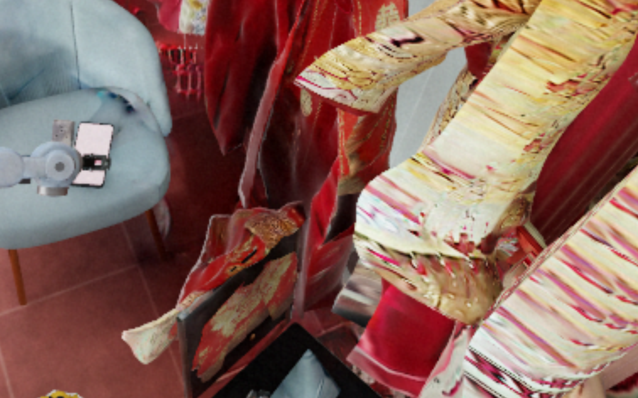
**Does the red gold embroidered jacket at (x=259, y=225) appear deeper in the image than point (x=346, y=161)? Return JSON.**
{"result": true}

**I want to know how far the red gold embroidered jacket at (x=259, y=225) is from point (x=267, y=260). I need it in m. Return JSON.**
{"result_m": 0.08}

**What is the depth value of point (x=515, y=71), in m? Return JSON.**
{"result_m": 0.76}

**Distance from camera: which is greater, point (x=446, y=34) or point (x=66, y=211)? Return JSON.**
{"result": "point (x=66, y=211)"}

